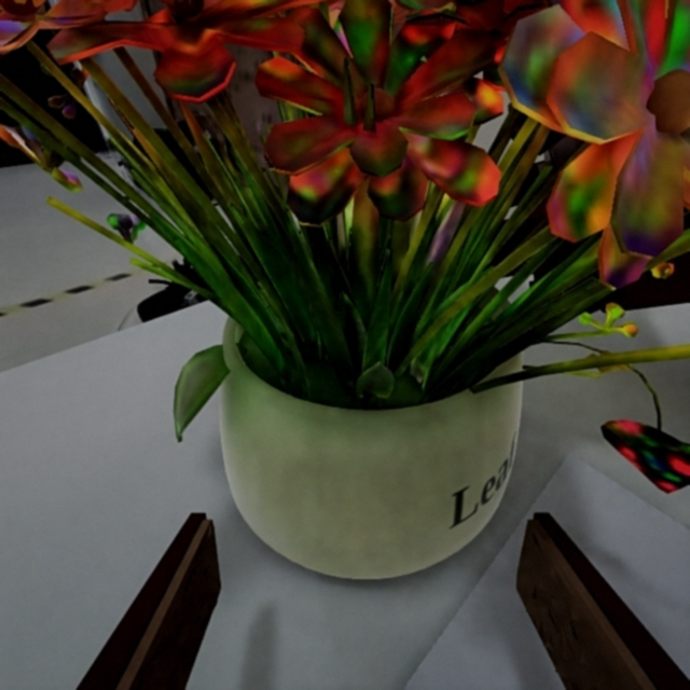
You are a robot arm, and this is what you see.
Q: which one is more distant the cream flower pot seen at [382, 326] or the surface at [281, 429]
1: the surface at [281, 429]
2: the cream flower pot seen at [382, 326]
A: 1
Q: Compute the depth of the surface at [427, 215] in camera coordinates.
1: 16.5 cm
2: 3.6 cm
3: 7.8 cm
A: 3
Q: Can you tell how far the surface at [504, 147] is from the camera?
1: 8.2 cm
2: 12.4 cm
3: 5.5 cm
4: 18.6 cm
A: 1
Q: Does the surface at [441, 293] or the surface at [294, 11] sit farther from the camera?
1: the surface at [441, 293]
2: the surface at [294, 11]
A: 1
Q: Is the surface at [132, 248] at less than 10 cm from the camera?
1: No
2: Yes
A: 2
Q: Tell me how far into the scene the surface at [209, 350] sits, measured from the camera.
1: 10.8 cm
2: 6.5 cm
A: 1
Q: Between the cream flower pot seen at [382, 326] and the surface at [441, 293], what's the distance?
1: 2.4 cm
2: 5.1 cm
3: 1.1 cm
4: 11.0 cm
A: 2
